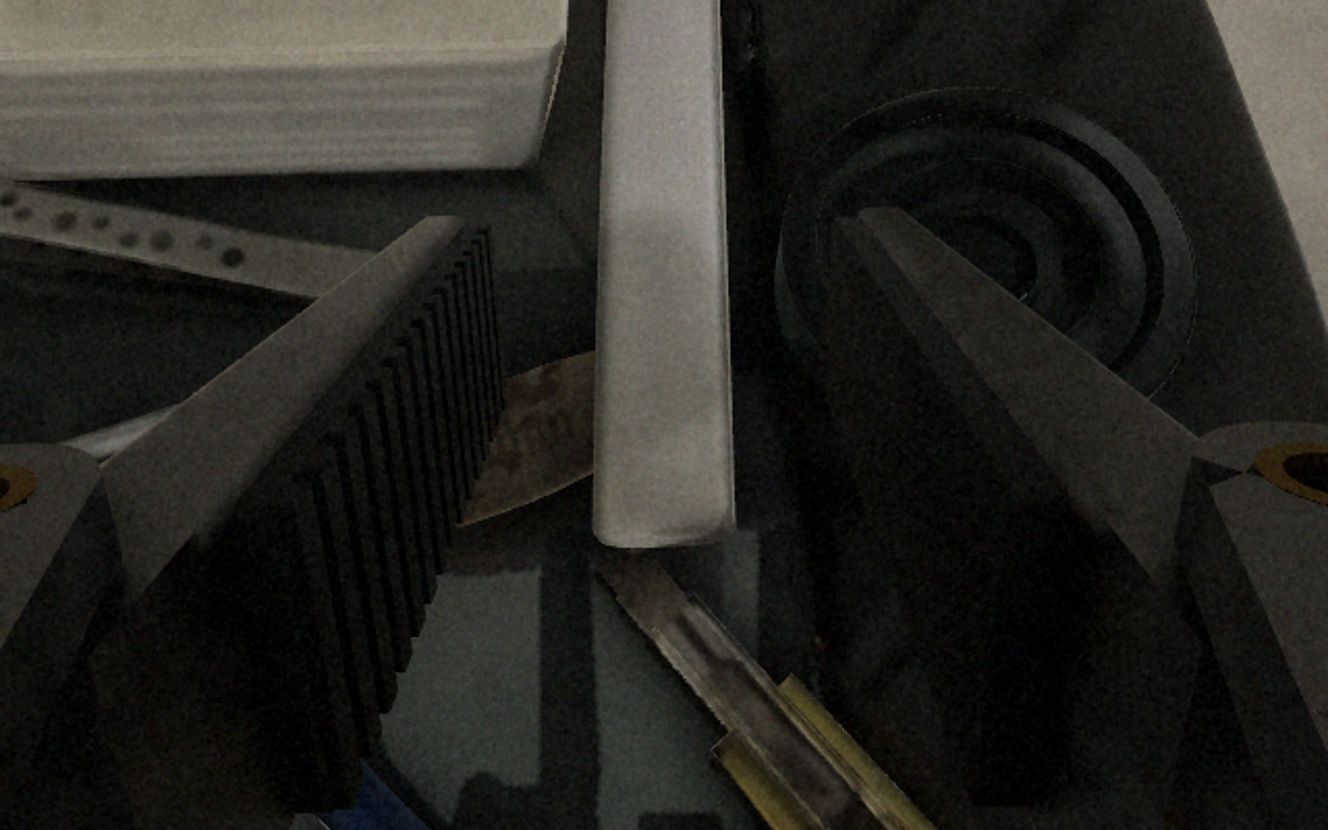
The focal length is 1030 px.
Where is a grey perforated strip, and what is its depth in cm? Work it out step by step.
Position in the image: (295, 264)
Edges: (180, 282), (189, 213)
Apparent span = √((189 - 180)² + (282 - 213)²) = 70 px
Actual span ≈ 1.1 cm
Depth = focal length · actual span / apparent span = 1030 · 1.1 / 70 = 16.2 cm
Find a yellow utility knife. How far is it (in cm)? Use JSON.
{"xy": [762, 723], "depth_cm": 13.6}
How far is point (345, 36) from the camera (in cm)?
15.2
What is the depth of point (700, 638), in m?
0.141
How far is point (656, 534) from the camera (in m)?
0.126
